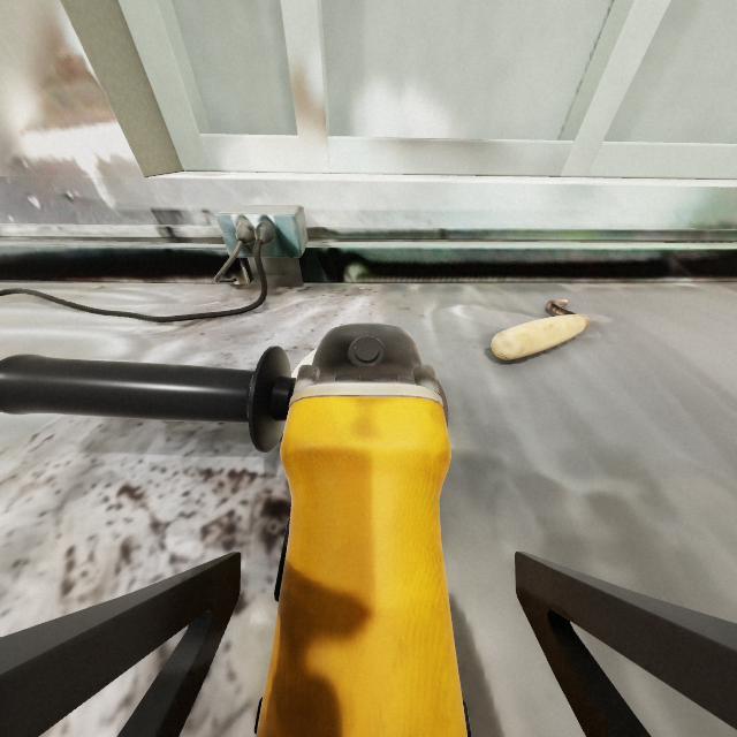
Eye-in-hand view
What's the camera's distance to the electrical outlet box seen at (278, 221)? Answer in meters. ~0.305 meters
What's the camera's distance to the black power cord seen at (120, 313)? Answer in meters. ~0.305 meters
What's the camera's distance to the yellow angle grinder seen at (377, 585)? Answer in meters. ~0.065 meters
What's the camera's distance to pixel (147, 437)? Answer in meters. ~0.186 meters
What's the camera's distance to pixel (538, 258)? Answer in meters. ~0.376 meters
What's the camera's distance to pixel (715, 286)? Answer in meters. ~0.406 meters
